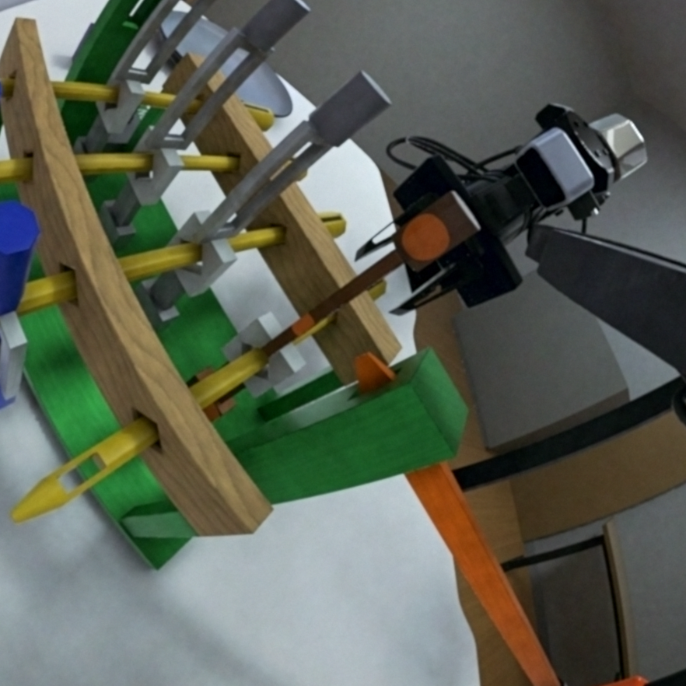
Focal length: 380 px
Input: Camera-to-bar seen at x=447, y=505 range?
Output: The camera is 0.117 m from the bar seen at x=447, y=505.
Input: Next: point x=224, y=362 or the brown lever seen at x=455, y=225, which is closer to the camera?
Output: The brown lever seen at x=455, y=225 is the nearer one.
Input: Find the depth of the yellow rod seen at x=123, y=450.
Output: Estimated at 0.075 m.
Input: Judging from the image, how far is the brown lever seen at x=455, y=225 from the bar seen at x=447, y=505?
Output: About 0.091 m.
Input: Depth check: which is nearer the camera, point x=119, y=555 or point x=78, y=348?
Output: Point x=78, y=348 is in front.
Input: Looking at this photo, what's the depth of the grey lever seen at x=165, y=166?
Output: That's 0.116 m.
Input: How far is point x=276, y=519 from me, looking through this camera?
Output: About 0.198 m from the camera.
